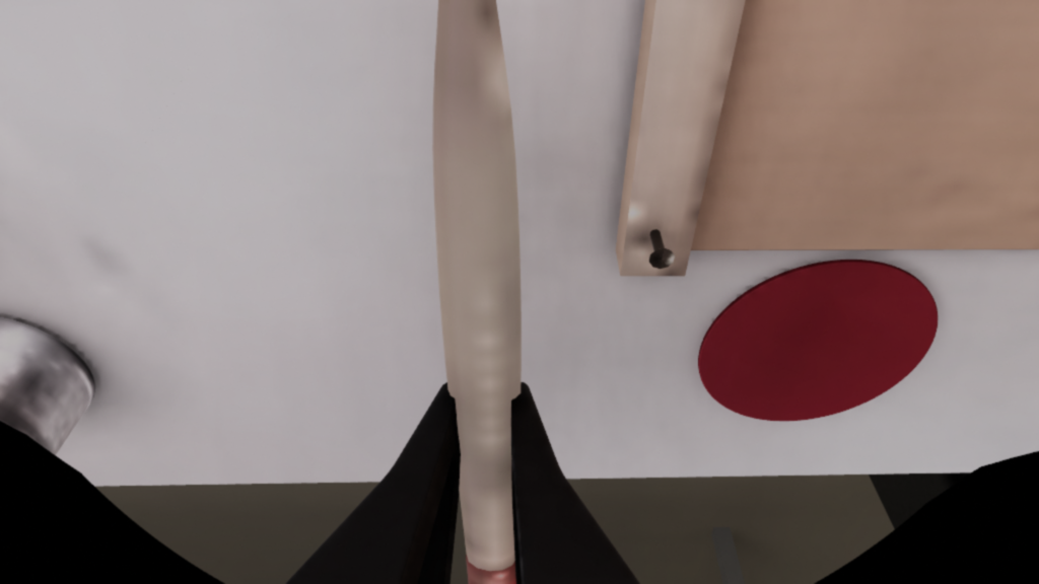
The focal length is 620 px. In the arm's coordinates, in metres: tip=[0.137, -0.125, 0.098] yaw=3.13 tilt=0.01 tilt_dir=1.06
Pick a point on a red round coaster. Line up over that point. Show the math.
Red round coaster: pixel (858, 324)
Going straight down, the gripper lands at: (498, 201)
Error right in the picture ≈ 0.137 m
Error up in the picture ≈ -0.052 m
Picture right, in the arm's axes = (cos(yaw), sin(yaw)) = (cos(3.13), sin(3.13)) = (-1.000, 0.012)
Picture up, in the arm's axes = (-sin(yaw), cos(yaw)) = (-0.012, -1.000)
Move = error right * picture right + error up * picture up = 0.137 * (-1.000, 0.012) + (-0.052) * (-0.012, -1.000) = (-0.136, 0.054) m
New position = tip + move = (0.137, -0.125) + (-0.136, 0.054) = (0.001, -0.071) m
Distance to move = sqrt((-0.136)^2 + 0.054^2) = 0.146 m
Already lined up (within 0.02 m)? 0.146 >= 0.02, so no
